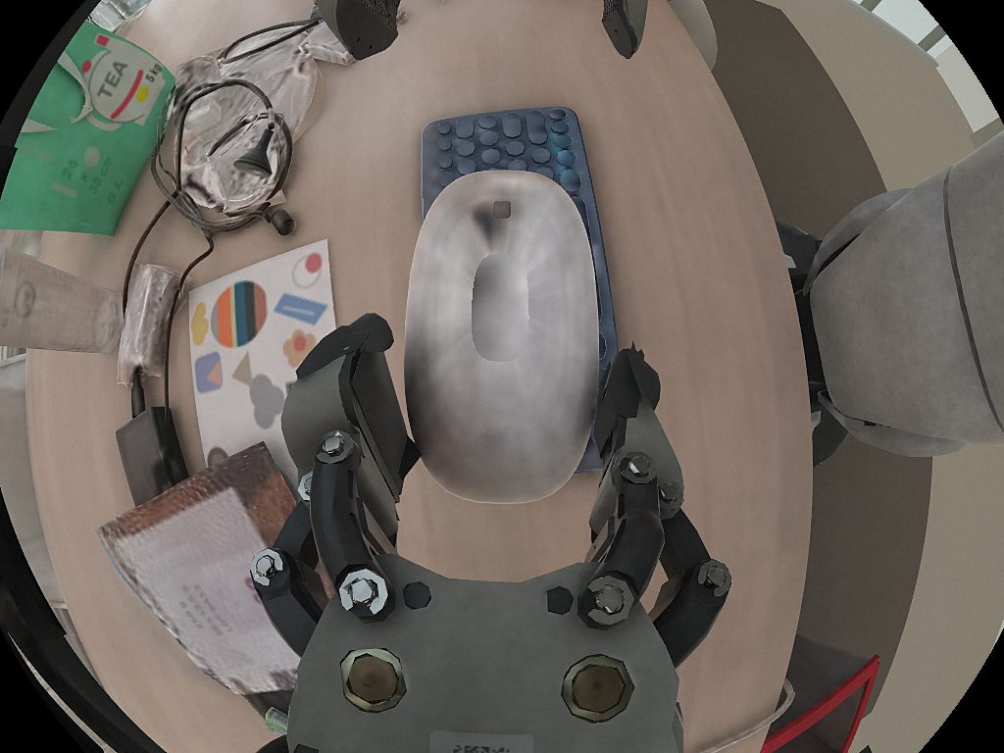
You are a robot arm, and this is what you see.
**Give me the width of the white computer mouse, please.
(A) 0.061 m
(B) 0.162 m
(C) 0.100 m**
(A)

